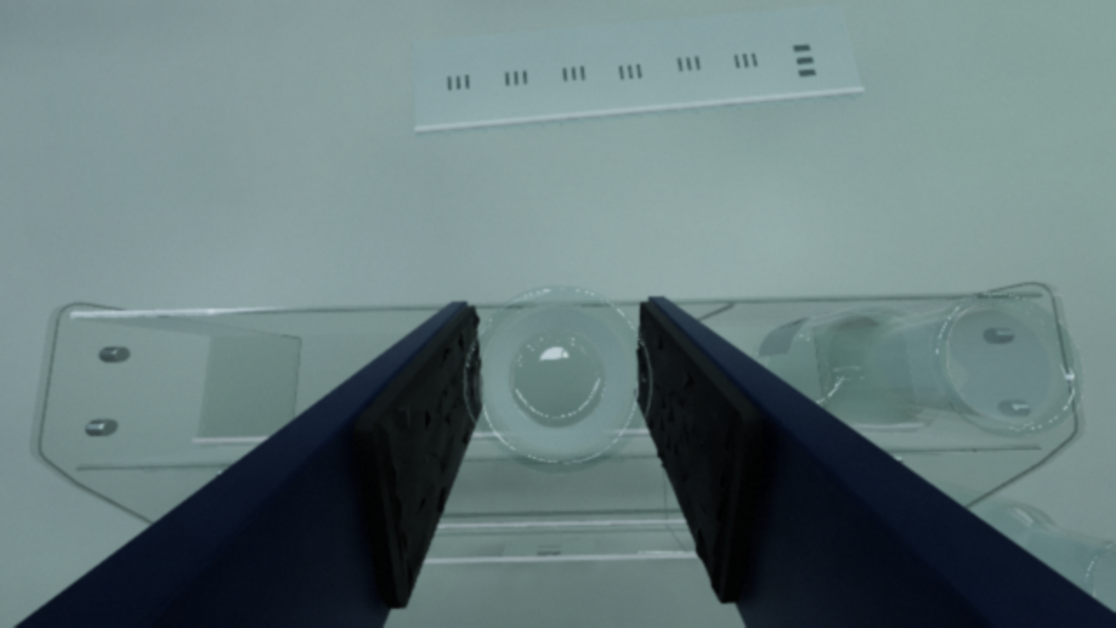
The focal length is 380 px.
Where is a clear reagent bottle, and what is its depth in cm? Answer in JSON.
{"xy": [586, 403], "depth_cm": 15.0}
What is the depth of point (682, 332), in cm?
6.3
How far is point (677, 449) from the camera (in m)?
0.06
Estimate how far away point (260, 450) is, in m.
0.03
